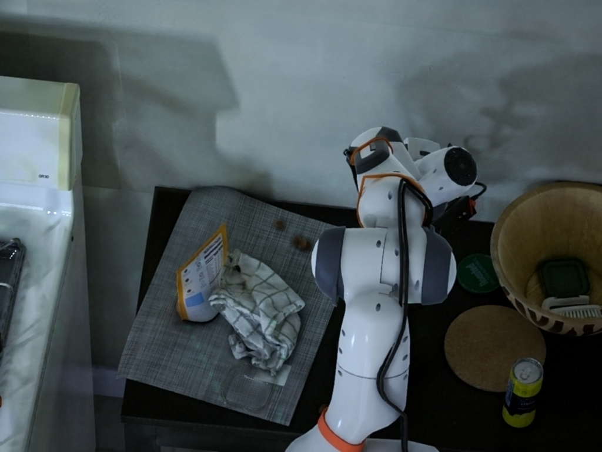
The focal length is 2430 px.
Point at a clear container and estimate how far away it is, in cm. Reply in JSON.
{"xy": [235, 391], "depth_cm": 429.1}
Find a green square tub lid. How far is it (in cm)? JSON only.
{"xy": [572, 273], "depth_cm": 445.5}
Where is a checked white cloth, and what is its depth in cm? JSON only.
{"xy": [253, 309], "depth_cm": 431.7}
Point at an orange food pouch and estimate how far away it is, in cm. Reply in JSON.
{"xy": [199, 277], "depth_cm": 427.9}
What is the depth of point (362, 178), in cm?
378.9
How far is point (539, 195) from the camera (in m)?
4.399
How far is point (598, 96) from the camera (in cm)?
421.7
